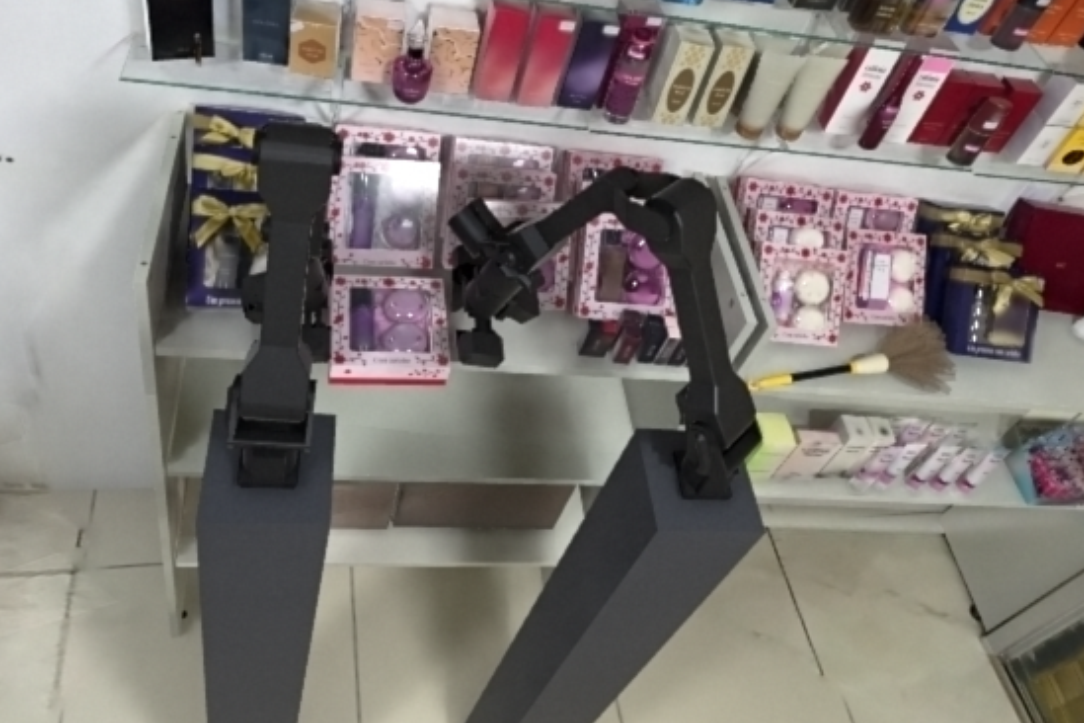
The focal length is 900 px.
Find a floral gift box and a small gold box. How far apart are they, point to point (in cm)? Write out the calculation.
Floral gift box: pixel (401, 330), depth ~ 131.0 cm
Small gold box: pixel (309, 42), depth ~ 127.2 cm
Difference in the image plane ~ 43.0 cm
Depth difference = 131.0 - 127.2 = 3.8 cm
Total distance = sqrt(difference in the image plane**2 + depth difference**2) = sqrt(43.0**2 + 3.8**2) = 43.2 cm
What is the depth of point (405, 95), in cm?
129.2
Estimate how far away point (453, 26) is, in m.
1.277
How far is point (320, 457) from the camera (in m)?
1.032
